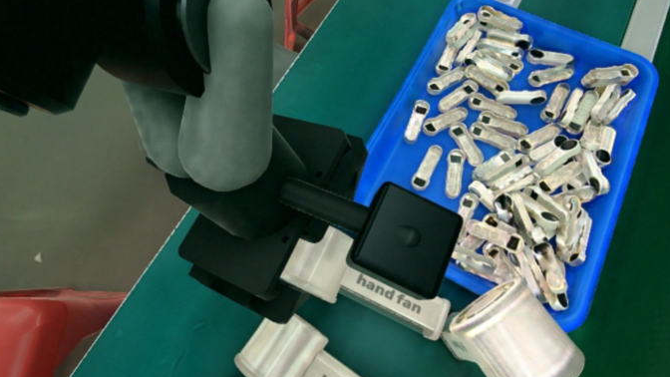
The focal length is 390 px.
[request] What's the camera-distance offset of the off-white plastic casing at pixel [478, 34] beyond the white fan at pixel [500, 336]? Use a full sentence.
[reply] The off-white plastic casing at pixel [478, 34] sits deeper in the scene than the white fan at pixel [500, 336], by 230 millimetres.
[request] what is distance of pixel [220, 368] to the camera
Use a full sentence.
[reply] The camera is separated from pixel [220, 368] by 362 millimetres.
[request] Give the depth of pixel [126, 48] relative to the camera. Use a full sentence.
[reply] Pixel [126, 48] sits 130 millimetres from the camera.
[request] Give me the depth of pixel [412, 237]. Use a full sentence.
[reply] The depth at pixel [412, 237] is 169 millimetres.
[request] Depth of pixel [617, 180] from the viewer? Use a full sentence.
[reply] In this image, the depth of pixel [617, 180] is roughly 383 millimetres.
[request] Say the depth of pixel [162, 198]. Use a full sentence.
[reply] Along the camera's viewing axis, pixel [162, 198] is 1184 millimetres out.
